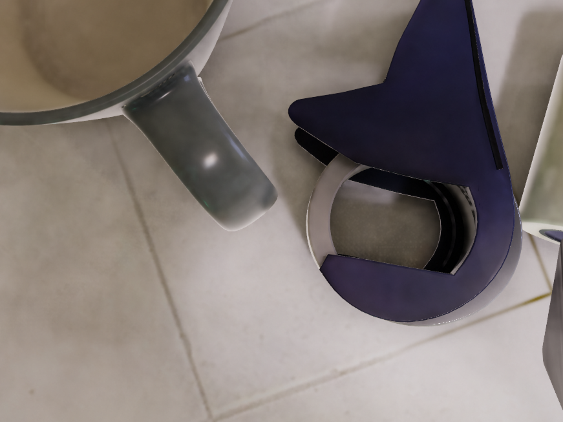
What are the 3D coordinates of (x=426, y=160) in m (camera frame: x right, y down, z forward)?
(0.035, -0.012, 0.232)

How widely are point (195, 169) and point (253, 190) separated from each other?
14mm

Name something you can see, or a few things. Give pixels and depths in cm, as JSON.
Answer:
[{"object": "packing tape dispenser", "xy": [410, 119], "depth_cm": 23.2}]

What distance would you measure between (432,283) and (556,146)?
0.166 feet

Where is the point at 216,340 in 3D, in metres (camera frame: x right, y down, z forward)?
(-0.020, 0.039, 0.286)

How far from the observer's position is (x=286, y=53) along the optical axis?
29.1 cm

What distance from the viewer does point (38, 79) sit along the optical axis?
277mm

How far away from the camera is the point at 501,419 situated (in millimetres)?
281

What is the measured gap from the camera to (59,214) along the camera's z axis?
0.290m

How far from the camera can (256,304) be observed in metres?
0.286

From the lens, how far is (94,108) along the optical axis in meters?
0.188

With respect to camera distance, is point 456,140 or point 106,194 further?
point 106,194

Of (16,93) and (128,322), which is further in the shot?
(128,322)

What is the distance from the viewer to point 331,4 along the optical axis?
0.291m

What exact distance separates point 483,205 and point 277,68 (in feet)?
0.293

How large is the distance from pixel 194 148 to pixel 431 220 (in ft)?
0.360

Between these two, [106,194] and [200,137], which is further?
[106,194]

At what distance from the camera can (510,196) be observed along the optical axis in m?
0.230
